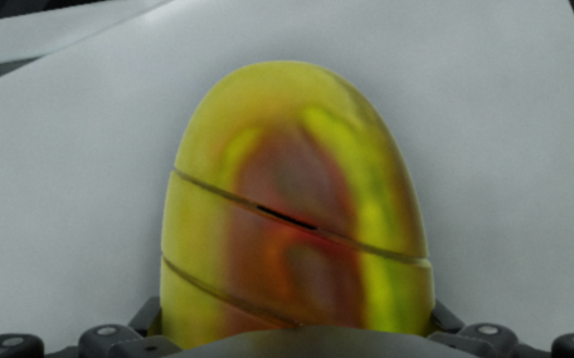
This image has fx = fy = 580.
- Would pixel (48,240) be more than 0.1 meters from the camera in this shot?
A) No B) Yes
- B
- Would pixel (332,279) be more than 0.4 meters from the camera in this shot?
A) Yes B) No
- B
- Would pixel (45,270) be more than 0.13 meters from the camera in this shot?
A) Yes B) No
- A
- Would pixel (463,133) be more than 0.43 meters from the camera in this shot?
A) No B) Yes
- A
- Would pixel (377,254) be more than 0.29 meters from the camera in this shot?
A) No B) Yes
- A
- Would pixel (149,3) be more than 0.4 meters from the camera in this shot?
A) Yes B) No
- B
